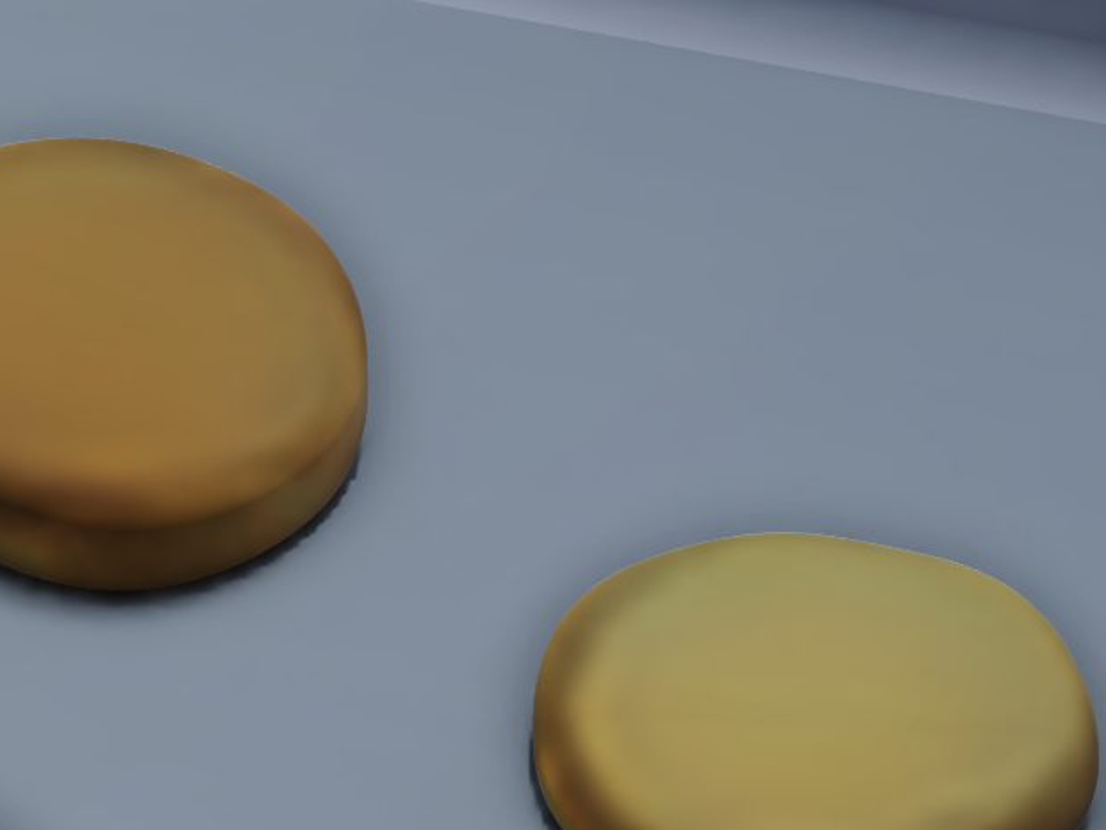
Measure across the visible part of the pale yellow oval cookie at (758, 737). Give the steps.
Actual span ≈ 4.2 cm
Opposite edges: (533, 737), (1098, 737)
Span in the image = 1098 - 533 = 565 px
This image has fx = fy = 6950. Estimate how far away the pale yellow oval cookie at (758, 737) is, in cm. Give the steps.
Depth = focal length · actual span / span in the image = 6950 · 4.2 / 565 = 51.7 cm
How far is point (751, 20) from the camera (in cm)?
58.1
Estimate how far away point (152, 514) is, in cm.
53.2
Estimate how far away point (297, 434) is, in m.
0.537
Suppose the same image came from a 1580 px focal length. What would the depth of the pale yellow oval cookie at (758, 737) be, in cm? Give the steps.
Depth = focal length · actual span / span in the image = 1580 · 4.2 / 565 = 11.7 cm
